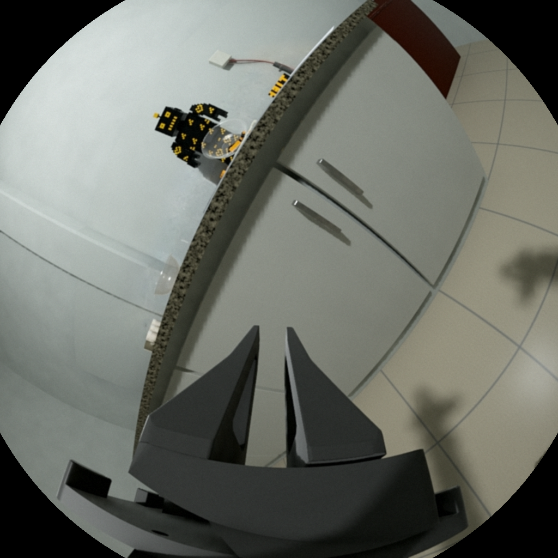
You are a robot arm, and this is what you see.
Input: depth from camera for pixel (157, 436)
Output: 3.6 centimetres.
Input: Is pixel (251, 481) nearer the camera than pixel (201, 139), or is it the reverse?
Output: Pixel (251, 481).
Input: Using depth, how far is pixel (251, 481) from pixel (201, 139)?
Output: 93.1 centimetres.
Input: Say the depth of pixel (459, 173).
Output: 48.8 centimetres.
